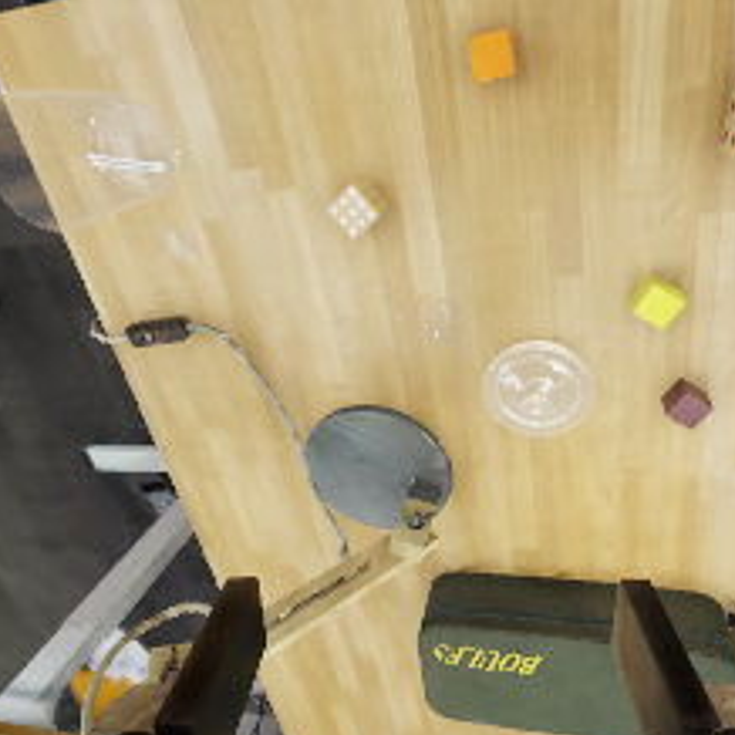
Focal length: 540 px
closer to camera (the desk lamp at column 355, row 446 vs the surface at column 510, row 69) ... surface at column 510, row 69
depth order the surface at column 234, row 163 vs the surface at column 578, row 72 - farther ... surface at column 234, row 163
the surface at column 413, row 187 vs the surface at column 564, row 82 depth delta (mm) ... 69
depth reading for the surface at column 116, row 65 (mm) ... 436
the surface at column 537, row 490 z distance from camera (mm) ... 502
